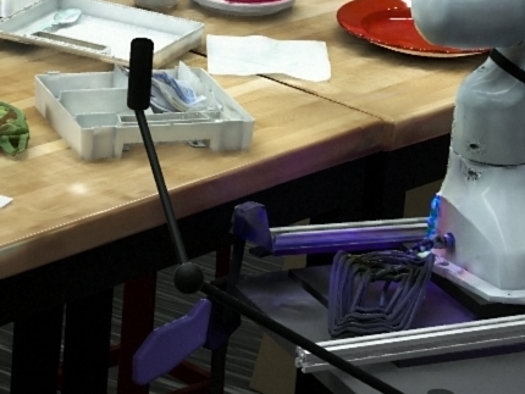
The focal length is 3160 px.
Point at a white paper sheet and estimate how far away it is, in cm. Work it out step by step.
Location: (247, 57)
Edges: (207, 52), (329, 61)
Apparent size = sqrt((329 - 207)^2 + (61 - 52)^2) = 122 px
True size: about 16.6 cm
Distance from the camera = focal length * true size / apparent size = 3160 * 16.6 / 122 = 430.0 cm
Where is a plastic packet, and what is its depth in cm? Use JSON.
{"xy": [160, 76], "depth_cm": 396.2}
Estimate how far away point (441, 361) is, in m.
3.722
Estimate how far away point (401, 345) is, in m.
3.686
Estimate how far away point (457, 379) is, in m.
3.681
